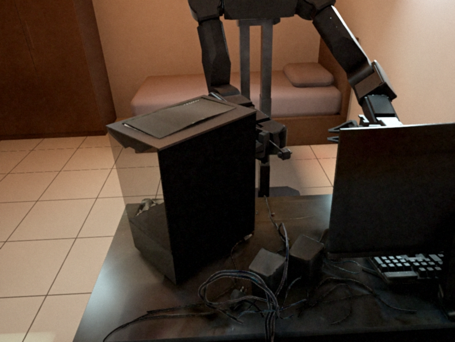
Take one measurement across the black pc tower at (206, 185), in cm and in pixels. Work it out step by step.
Actual size ≈ 35.0 cm
Edge pixels: (124, 205), (255, 174)
Size in pixels = √((255 - 124)² + (205 - 174)²) = 135 px
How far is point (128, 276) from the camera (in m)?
0.896
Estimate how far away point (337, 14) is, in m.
1.205
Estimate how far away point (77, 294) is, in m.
1.792
